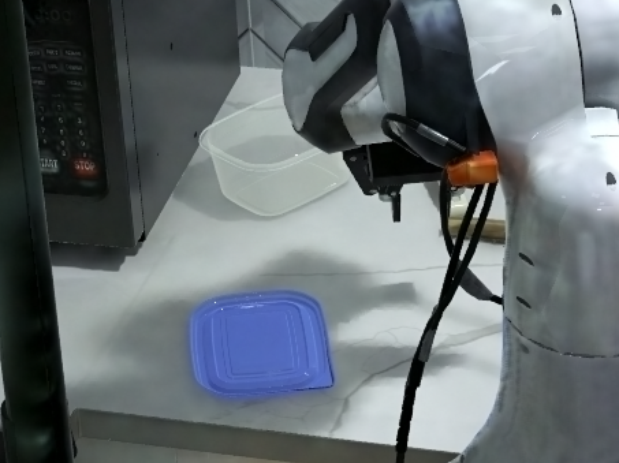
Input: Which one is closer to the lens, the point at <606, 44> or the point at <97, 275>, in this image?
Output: The point at <606, 44>
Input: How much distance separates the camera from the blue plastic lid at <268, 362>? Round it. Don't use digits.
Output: Two hundred five centimetres
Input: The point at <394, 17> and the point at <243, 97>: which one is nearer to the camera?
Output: The point at <394, 17>
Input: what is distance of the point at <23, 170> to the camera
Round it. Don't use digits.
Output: One hundred eighteen centimetres
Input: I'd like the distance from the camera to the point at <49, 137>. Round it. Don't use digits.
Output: Two hundred fifteen centimetres
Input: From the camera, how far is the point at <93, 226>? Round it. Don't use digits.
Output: Two hundred eighteen centimetres
